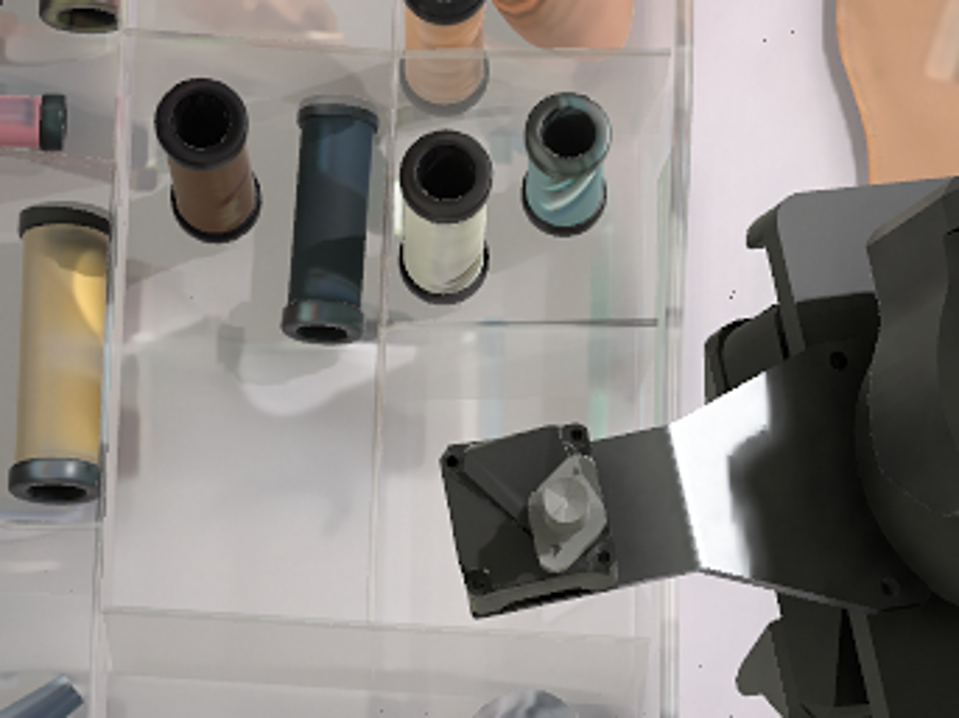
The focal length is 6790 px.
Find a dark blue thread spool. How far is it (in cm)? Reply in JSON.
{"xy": [328, 233], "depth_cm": 138.0}
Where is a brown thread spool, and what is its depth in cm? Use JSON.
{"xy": [194, 141], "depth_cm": 136.5}
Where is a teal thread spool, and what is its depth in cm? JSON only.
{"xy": [568, 205], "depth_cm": 138.3}
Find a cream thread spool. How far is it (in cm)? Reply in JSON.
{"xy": [445, 241], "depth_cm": 136.0}
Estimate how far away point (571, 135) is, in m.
1.381
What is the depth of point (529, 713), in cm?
135.6
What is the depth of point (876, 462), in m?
1.146
